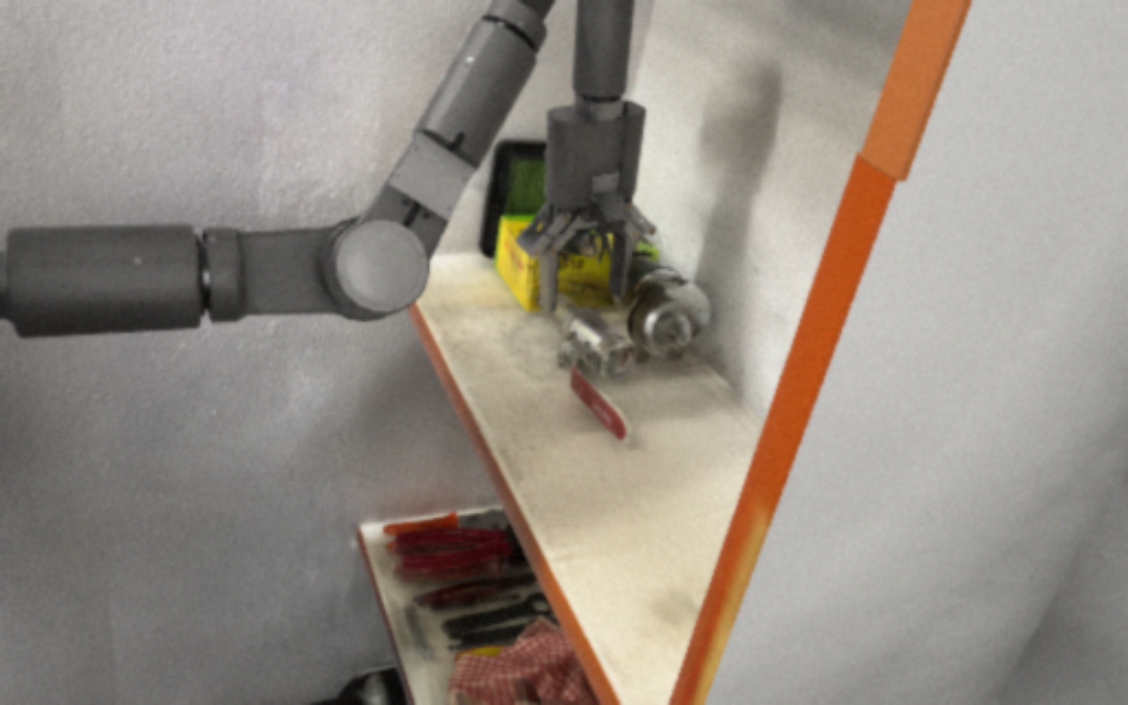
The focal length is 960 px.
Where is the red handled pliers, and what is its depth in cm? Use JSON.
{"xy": [461, 558], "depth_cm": 120.0}
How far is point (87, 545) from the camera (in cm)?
114.0
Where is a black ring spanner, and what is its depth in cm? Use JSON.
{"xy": [485, 617], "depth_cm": 117.2}
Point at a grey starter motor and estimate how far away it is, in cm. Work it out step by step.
Location: (655, 285)
Edge pixels: (633, 341), (680, 275)
Apparent span = sqrt((680 - 633)^2 + (341 - 275)^2) = 81 px
Actual span: about 8.4 cm
Distance from the camera = focal length * actual span / apparent span = 960 * 8.4 / 81 = 99.6 cm
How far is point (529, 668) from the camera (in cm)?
105.5
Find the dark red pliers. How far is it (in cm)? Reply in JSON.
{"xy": [505, 584], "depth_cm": 121.9}
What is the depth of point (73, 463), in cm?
107.7
